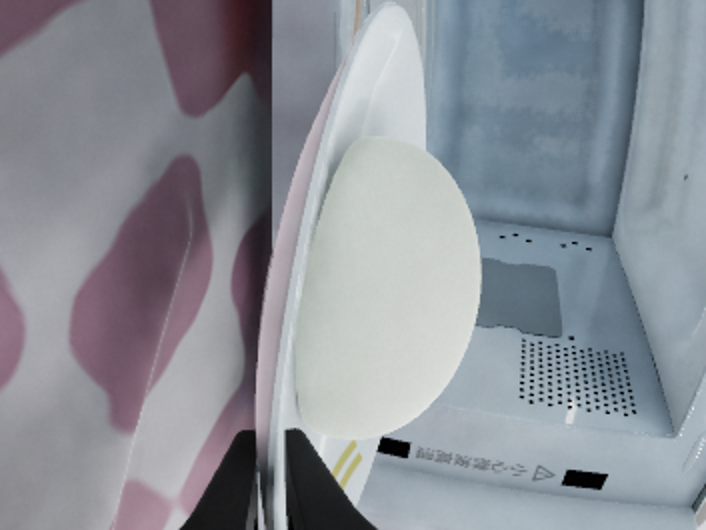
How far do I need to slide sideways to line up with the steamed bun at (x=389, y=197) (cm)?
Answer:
Right: 2.8 cm.
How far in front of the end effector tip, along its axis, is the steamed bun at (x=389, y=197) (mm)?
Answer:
40 mm.
